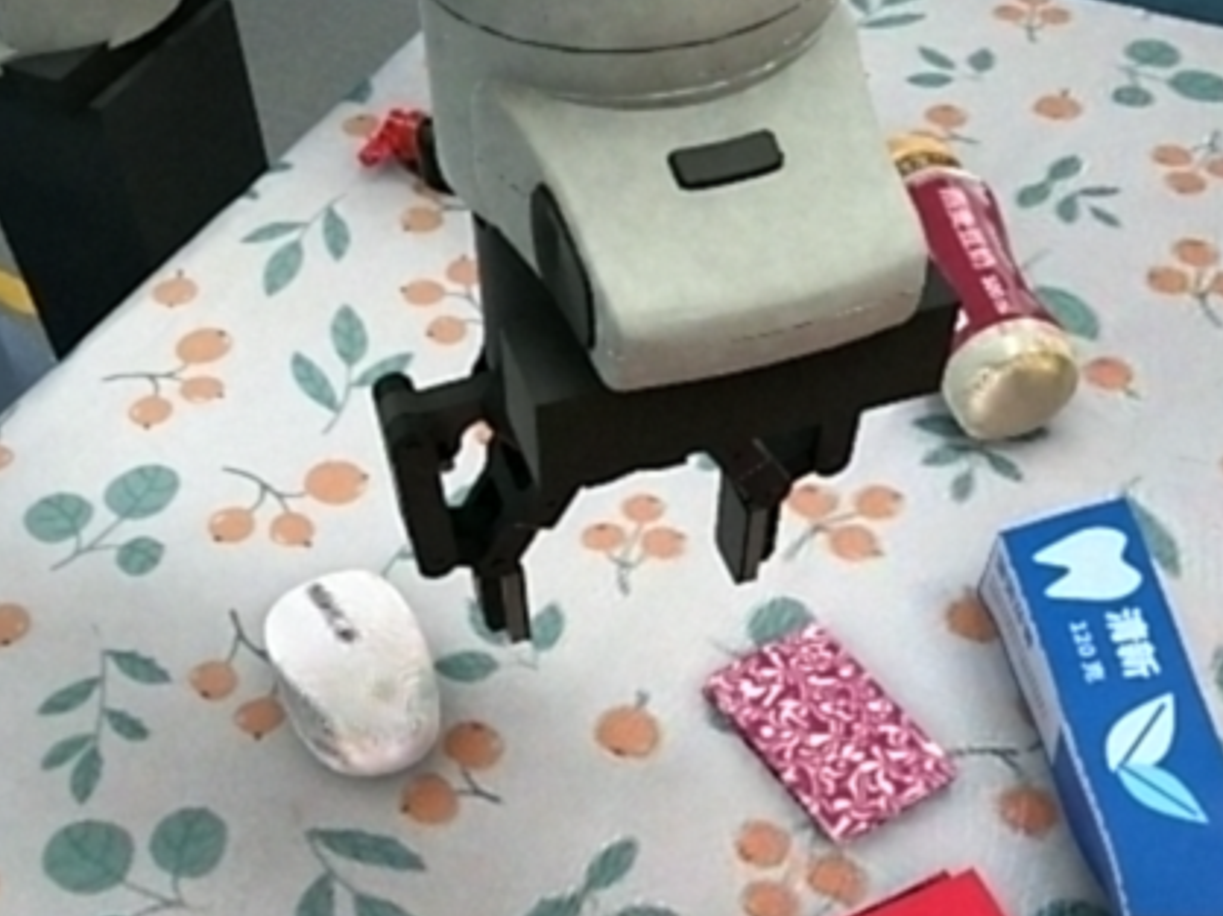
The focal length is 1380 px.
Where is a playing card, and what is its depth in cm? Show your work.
Position in the image: (826, 715)
Endpoints: (767, 646), (900, 810)
Span in pixels = √((900 - 767)² + (810 - 646)²) = 211 px
Real span ≈ 8.6 cm
Depth = focal length · real span / span in pixels = 1380 · 8.6 / 211 = 56.2 cm
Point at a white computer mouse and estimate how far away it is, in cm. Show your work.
Position in the image: (358, 703)
Endpoints: (283, 699), (426, 651)
Span in pixels = √((426 - 283)² + (699 - 651)²) = 151 px
Real span ≈ 5.9 cm
Depth = focal length · real span / span in pixels = 1380 · 5.9 / 151 = 53.9 cm
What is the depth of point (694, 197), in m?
0.26
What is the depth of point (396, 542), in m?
0.61
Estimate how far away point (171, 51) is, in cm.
88.0
